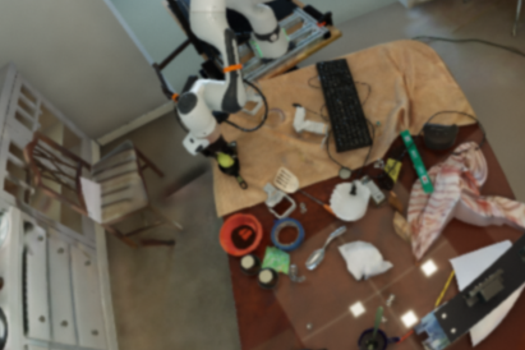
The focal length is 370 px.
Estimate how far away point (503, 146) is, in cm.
180.1
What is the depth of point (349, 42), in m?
2.580
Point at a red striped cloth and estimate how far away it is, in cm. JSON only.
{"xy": [478, 210], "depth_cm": 94.5}
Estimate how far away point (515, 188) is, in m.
1.666
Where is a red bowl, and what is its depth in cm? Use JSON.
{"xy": [244, 239], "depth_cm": 122.8}
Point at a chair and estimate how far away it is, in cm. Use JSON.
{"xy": [130, 198], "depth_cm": 192.0}
